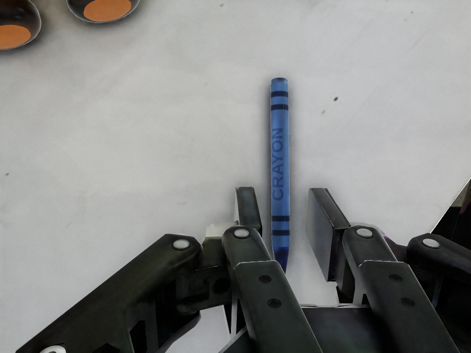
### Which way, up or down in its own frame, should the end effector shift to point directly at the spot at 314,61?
up

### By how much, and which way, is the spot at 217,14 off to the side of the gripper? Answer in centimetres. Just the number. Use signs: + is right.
-2.4

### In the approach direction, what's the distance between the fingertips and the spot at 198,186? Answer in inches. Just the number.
0.5

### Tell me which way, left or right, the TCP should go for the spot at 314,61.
right

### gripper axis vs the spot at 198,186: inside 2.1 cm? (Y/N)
N

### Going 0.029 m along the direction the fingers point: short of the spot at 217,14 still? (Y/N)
Y

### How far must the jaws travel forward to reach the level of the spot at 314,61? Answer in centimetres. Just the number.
3.9

